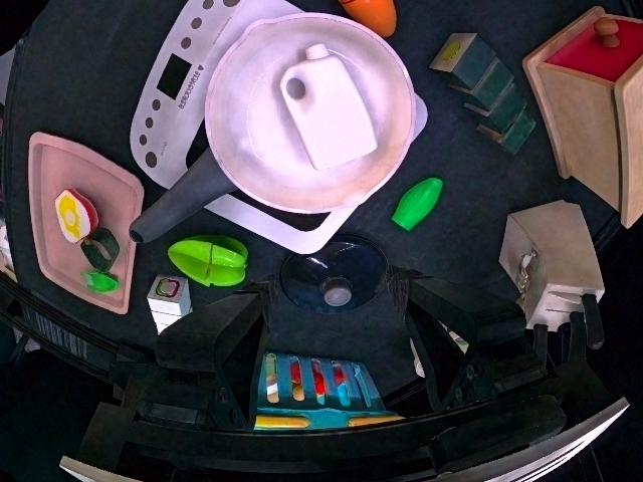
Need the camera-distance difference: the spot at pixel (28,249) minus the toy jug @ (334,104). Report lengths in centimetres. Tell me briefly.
By about 10.6 centimeters.
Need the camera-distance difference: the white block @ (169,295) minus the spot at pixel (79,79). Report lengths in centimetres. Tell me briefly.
By about 11.3 centimeters.
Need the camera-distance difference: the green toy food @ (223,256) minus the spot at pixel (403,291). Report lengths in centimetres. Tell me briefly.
By about 11.0 centimeters.
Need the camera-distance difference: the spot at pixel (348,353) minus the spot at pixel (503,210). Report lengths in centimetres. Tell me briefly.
By about 13.9 centimeters.
